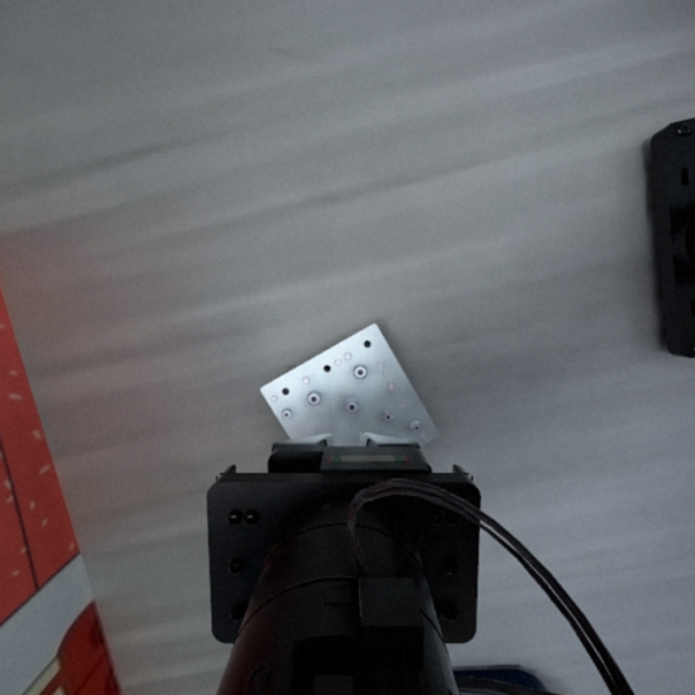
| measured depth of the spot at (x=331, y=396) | 22.7 cm |
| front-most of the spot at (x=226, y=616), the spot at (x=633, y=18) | the spot at (x=226, y=616) |
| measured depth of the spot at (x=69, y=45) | 23.7 cm |
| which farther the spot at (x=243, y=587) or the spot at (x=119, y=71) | the spot at (x=119, y=71) |
